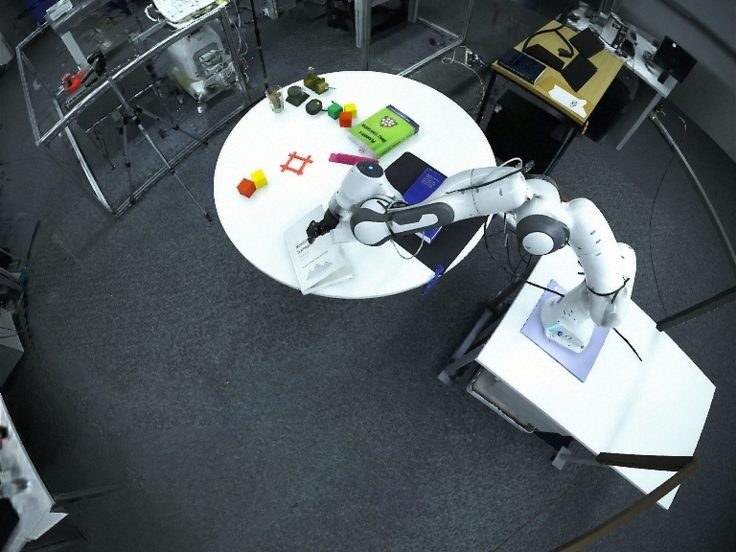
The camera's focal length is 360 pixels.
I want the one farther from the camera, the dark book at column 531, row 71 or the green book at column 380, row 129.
dark book
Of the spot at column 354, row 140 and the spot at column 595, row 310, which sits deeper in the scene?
spot at column 354, row 140
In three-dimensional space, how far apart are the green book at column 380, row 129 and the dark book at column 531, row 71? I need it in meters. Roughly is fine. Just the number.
1.0
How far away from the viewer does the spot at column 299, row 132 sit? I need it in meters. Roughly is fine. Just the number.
1.5
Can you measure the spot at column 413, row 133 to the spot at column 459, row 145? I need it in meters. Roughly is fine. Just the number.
0.2
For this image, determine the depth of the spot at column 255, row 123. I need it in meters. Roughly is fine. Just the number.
1.5
